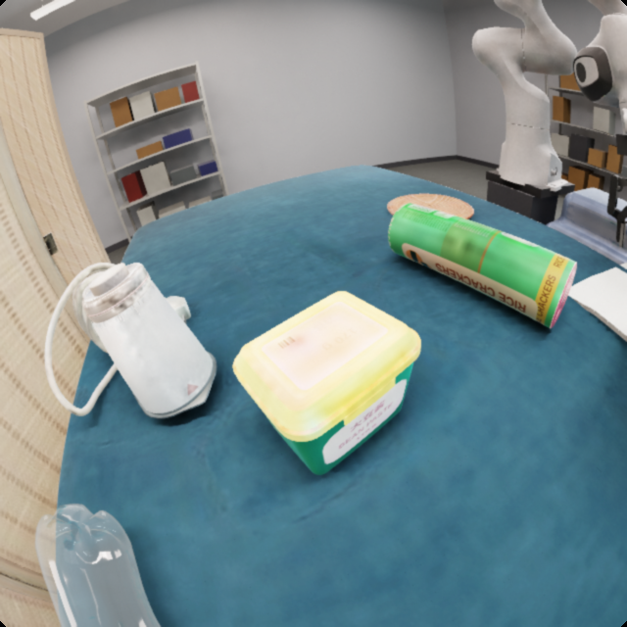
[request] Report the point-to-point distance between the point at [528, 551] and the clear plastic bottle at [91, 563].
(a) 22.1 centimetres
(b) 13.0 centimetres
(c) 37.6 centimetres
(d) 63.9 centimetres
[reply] (a)
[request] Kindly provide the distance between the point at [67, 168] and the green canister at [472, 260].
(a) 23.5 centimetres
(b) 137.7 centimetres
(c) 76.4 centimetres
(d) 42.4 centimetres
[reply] (b)
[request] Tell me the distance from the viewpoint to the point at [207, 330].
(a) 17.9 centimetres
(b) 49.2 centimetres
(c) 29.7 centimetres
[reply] (c)
